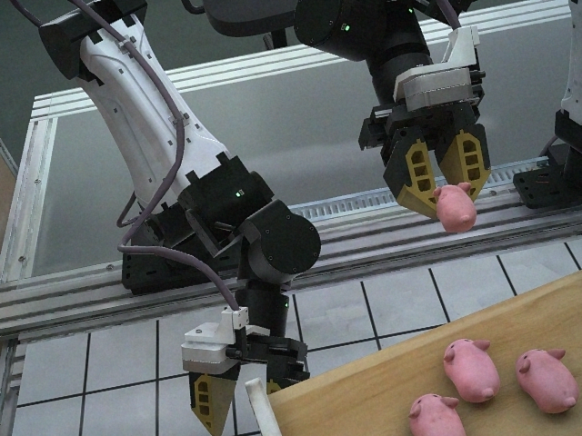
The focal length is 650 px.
The spot at column 573, row 180 is at a depth of 0.952 m.
Between the pink pig toy at column 455, row 200 and the spot at column 235, row 18, the nearer to the camera turns out to be the pink pig toy at column 455, row 200.
The distance from the spot at column 529, row 398 to the pink pig toy at column 455, row 200 is 0.163 m.
